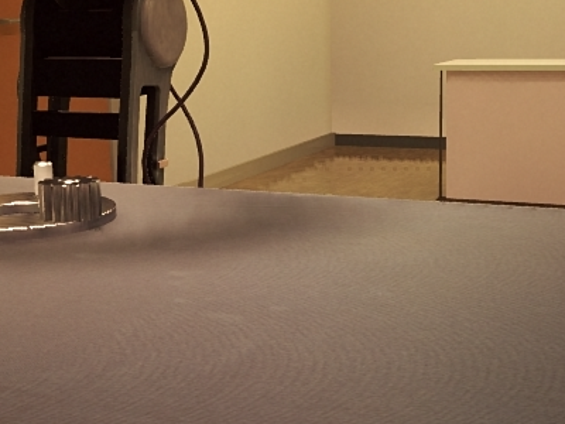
the silver gear at column 79, row 199 distance from the surface at column 528, row 413 (centimeters) = 38.1
the surface at column 560, row 225 distance from the surface at column 541, row 289 (centimeters) = 15.9
the surface at column 499, row 363 distance from the surface at column 79, row 202 (centimeters) = 34.0
the surface at column 464, row 293 distance from the surface at column 253, row 332 (centimeters) = 12.1
